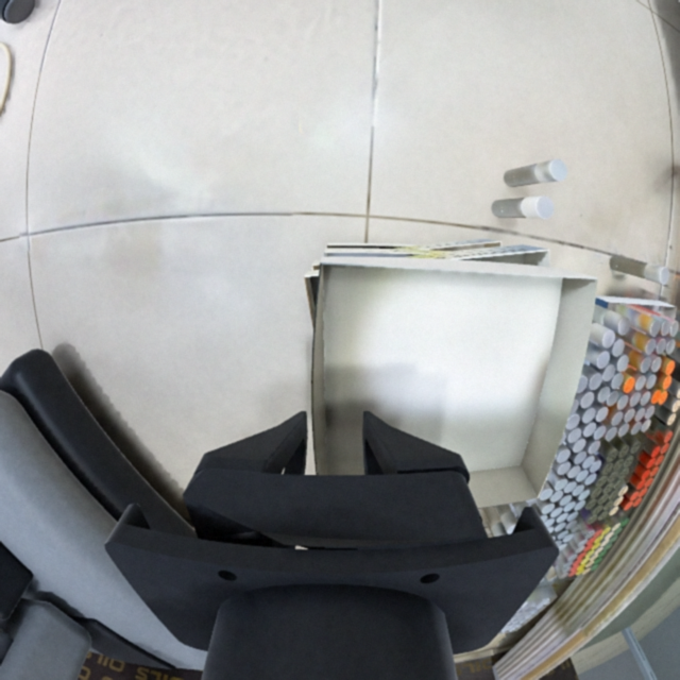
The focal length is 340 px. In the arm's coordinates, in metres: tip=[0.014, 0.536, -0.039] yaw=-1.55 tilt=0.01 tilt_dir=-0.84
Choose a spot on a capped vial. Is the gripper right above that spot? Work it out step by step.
Capped vial: at (636, 268)
Spot straight below the gripper: (335, 385)
Error right in the picture ≈ 0.312 m
Error up in the picture ≈ 0.075 m
Picture right, in the arm's axes = (cos(yaw), sin(yaw)) = (cos(-1.55), sin(-1.55)) = (0.021, -1.000)
Picture up, in the arm's axes = (-sin(yaw), cos(yaw)) = (1.000, 0.021)
Move = error right · picture right + error up · picture up = 0.312 · (0.021, -1.000) + 0.075 · (1.000, 0.021) = (0.082, -0.310) m
Goal = tip + move = (0.014, 0.536) + (0.082, -0.310) = (0.096, 0.226) m
Length of the move = √(0.082² + (-0.310)²) = 0.321 m
Lined up (within 0.02 m)? 0.321 ≥ 0.02, so no
